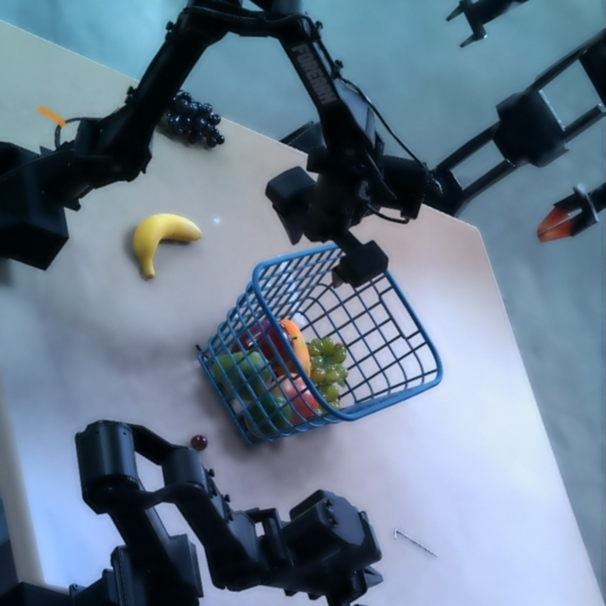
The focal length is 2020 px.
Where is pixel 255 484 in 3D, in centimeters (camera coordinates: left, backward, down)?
(6.4, -271.3, 24.3)

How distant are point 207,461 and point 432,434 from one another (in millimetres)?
562

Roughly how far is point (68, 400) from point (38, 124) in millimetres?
460

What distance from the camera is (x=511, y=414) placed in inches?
131.51

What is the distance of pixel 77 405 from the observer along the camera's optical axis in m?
2.52

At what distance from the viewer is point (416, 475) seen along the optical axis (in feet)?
9.92

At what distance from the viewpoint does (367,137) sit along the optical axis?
243.9cm

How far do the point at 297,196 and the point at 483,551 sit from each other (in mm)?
730

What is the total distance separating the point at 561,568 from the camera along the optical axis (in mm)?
3193

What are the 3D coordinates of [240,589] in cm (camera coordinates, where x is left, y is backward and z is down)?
(6.8, -218.1, 30.8)

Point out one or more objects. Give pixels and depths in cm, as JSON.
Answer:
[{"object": "yellow banana", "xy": [184, 231], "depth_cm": 285.9}, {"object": "blue basket", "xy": [350, 414], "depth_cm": 263.9}, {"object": "dark grapes", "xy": [192, 117], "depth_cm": 302.6}]

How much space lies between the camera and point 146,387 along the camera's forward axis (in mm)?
2650

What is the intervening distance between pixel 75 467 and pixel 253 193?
77.2cm

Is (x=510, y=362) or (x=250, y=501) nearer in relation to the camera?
(x=250, y=501)

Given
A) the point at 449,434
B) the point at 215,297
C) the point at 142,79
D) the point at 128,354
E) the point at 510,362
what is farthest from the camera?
the point at 510,362

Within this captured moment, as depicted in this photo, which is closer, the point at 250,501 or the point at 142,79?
the point at 142,79

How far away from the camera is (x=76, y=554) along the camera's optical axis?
7.803ft

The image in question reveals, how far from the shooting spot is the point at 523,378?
3439 millimetres
